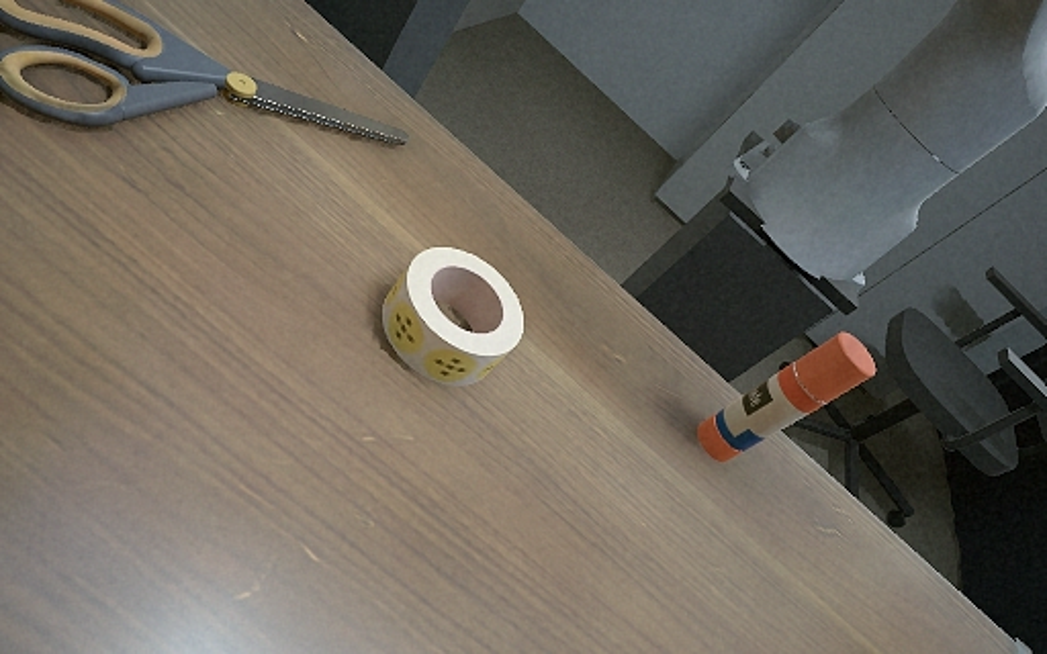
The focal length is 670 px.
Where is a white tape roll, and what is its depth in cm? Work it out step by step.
Location: (477, 283)
Endpoints: (405, 271), (497, 363)
Size in the image = sqrt((497 - 405)^2 + (363 - 271)^2) = 130 px
Real size ≈ 6.0 cm
Distance from the camera = focal length * real size / size in the image = 670 * 6.0 / 130 = 30.9 cm
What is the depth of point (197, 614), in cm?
20.6
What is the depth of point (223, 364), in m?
0.26
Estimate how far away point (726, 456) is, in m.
0.40
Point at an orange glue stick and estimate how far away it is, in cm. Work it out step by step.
Location: (749, 428)
Endpoints: (743, 394), (770, 436)
Size in the image = sqrt((770 - 743)^2 + (436 - 394)^2) = 50 px
Real size ≈ 2.7 cm
Distance from the camera = focal length * real size / size in the image = 670 * 2.7 / 50 = 36.2 cm
